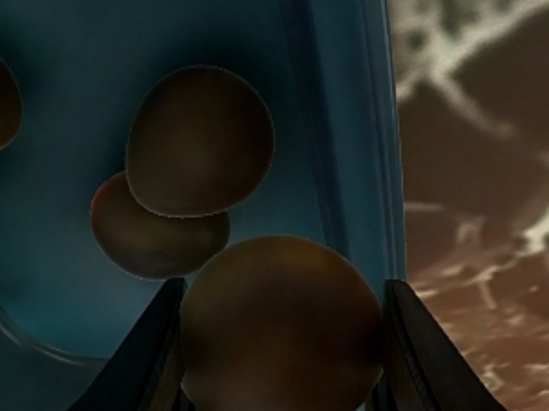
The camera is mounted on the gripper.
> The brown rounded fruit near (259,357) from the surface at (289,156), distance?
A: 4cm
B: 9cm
B
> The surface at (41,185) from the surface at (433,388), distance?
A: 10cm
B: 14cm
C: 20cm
B
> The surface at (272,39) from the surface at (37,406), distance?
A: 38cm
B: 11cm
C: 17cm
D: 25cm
C
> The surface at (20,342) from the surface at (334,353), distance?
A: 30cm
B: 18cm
B
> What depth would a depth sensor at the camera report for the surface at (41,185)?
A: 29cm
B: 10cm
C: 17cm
C
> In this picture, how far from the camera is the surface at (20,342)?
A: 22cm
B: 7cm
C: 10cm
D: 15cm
A
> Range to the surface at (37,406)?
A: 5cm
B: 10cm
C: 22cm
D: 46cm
C
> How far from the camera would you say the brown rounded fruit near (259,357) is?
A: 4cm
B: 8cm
B
